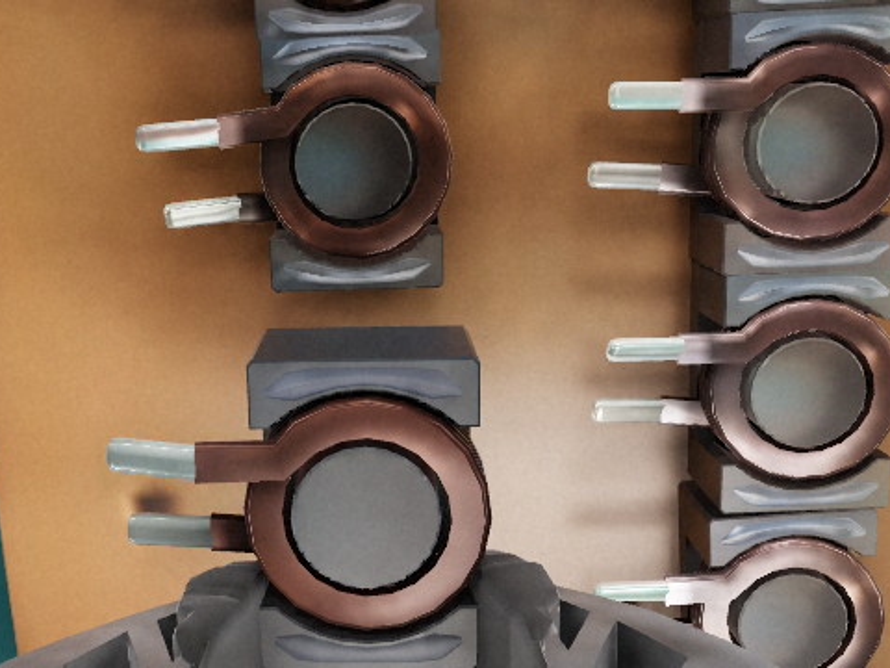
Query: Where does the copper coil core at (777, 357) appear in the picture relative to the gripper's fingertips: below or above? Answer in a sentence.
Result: The copper coil core at (777, 357) appears above the gripper's fingertips in the picture.
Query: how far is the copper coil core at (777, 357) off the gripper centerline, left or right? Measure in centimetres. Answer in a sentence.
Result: The lateral move that lines the hand up with the copper coil core at (777, 357) is 5.3 cm to the right.
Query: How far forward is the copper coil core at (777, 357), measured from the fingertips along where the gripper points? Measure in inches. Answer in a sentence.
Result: To be level with the copper coil core at (777, 357), the gripper must still advance 1.1 in.
